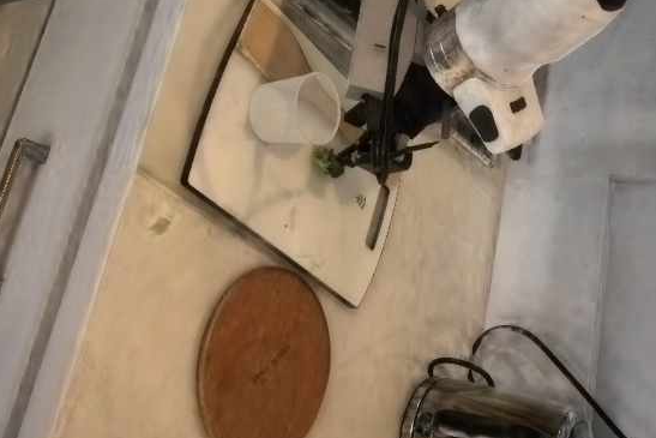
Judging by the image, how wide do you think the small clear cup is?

Approximately 6.2 cm

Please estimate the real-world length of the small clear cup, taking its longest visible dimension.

Approximately 8.8 cm

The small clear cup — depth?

Approximately 95.9 cm

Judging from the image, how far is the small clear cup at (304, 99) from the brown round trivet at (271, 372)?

Approximately 26.5 cm

